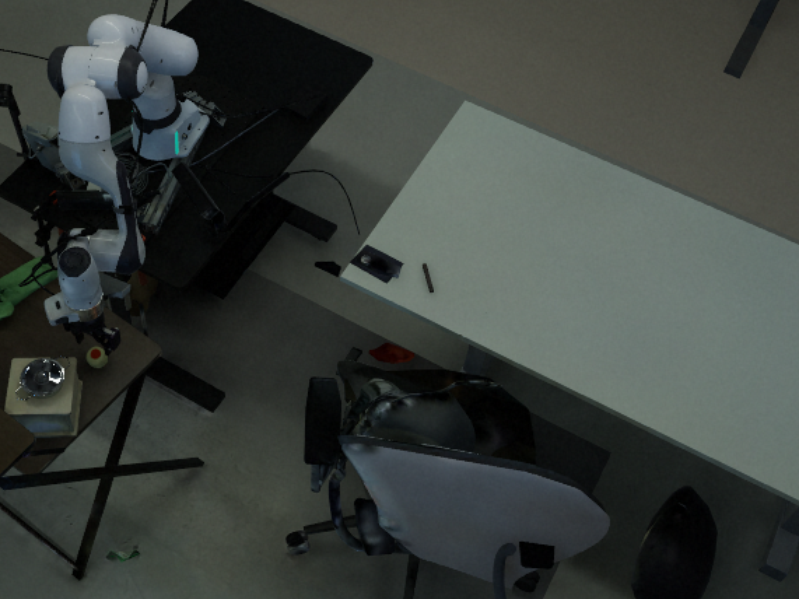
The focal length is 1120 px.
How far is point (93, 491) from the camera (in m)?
3.31
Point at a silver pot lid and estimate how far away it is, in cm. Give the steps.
Location: (51, 377)
Opposite edges: (19, 377), (64, 377)
Size in pixels = 64 - 19 = 45 px
Actual size: about 9.9 cm
Distance = focal length * actual size / size in pixels = 1120 * 9.9 / 45 = 246.4 cm
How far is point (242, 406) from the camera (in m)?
3.50
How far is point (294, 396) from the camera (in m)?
3.53
